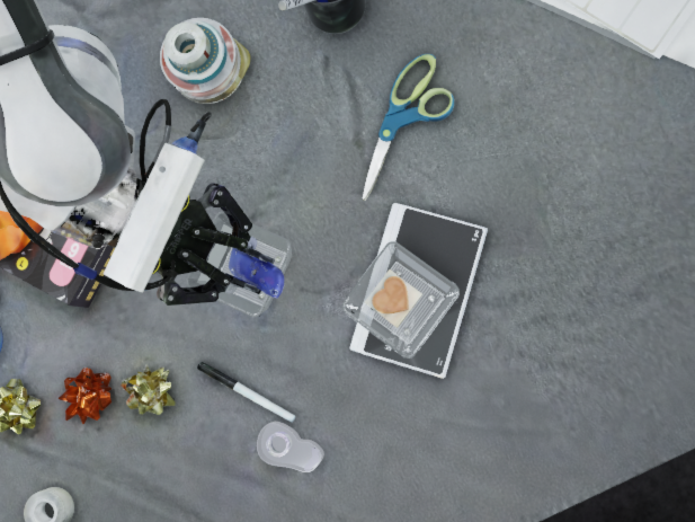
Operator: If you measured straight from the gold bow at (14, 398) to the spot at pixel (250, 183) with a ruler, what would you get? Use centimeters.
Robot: 41.4
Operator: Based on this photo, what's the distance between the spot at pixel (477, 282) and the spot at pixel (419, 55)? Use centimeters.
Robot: 29.9
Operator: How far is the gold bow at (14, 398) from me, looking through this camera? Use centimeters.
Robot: 101.5
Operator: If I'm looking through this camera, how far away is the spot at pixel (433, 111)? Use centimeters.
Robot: 100.5
